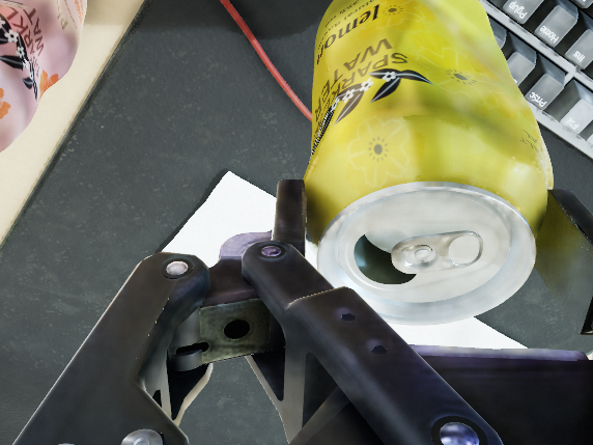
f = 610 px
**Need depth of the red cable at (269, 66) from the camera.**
Close to 30.7 centimetres.

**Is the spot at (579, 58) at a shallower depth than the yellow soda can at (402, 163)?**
No

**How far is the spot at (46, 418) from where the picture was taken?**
Looks like 8.1 centimetres.

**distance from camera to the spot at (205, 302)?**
The camera is 11.7 centimetres from the spot at (205, 302).

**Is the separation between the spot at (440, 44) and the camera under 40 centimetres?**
Yes

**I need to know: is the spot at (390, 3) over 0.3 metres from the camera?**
No

